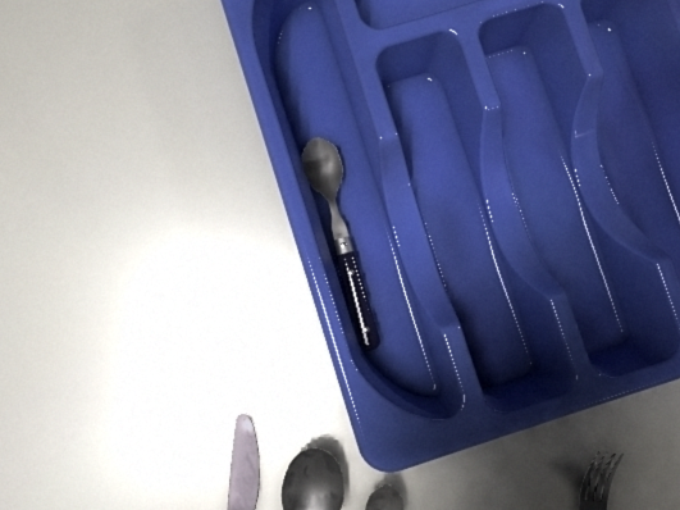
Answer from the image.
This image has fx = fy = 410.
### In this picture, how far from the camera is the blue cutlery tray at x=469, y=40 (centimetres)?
That's 25.1 centimetres.

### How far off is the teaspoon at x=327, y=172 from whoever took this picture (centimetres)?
29.2 centimetres from the camera.

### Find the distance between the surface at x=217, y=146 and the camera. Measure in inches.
About 11.9 inches.

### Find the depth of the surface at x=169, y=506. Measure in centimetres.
It's about 28.2 centimetres away.

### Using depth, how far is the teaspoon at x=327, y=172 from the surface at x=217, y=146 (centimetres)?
Around 8.1 centimetres.

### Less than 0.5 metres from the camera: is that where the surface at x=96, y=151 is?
yes

